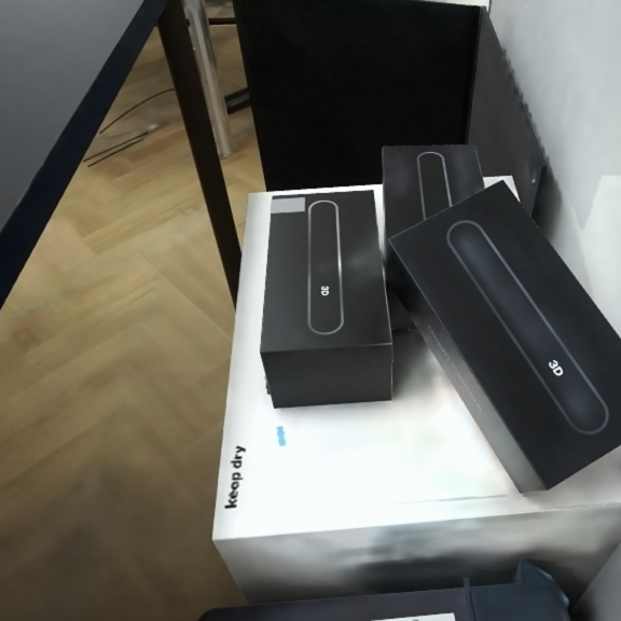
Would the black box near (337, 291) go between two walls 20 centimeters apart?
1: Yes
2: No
1
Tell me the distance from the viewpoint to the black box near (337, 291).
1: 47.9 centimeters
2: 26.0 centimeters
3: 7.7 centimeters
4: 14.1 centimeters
1
